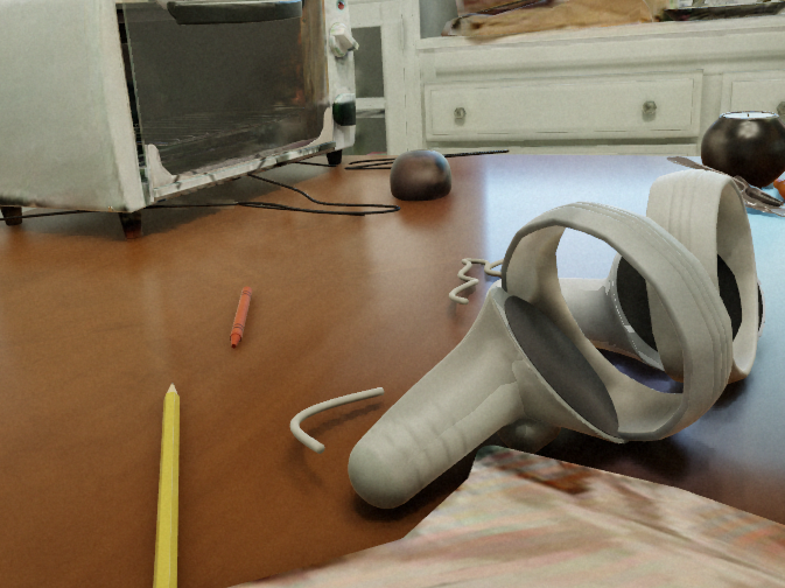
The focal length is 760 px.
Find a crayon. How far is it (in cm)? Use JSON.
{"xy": [236, 333], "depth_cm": 41.8}
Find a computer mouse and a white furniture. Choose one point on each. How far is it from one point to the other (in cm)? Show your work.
Computer mouse: at (419, 181), depth ≈ 68.6 cm
White furniture: at (483, 118), depth ≈ 188.3 cm
Difference in the image plane ≈ 40.5 cm
Depth difference = 188.3 - 68.6 = 119.7 cm
Distance = sqrt(difference in the image plane^2 + depth difference^2) = sqrt(40.5^2 + 119.7^2) = 126.4 cm
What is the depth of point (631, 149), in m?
1.810
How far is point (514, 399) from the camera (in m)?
0.274
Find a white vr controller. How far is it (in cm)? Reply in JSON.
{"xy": [475, 389], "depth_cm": 26.9}
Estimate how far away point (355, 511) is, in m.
0.267
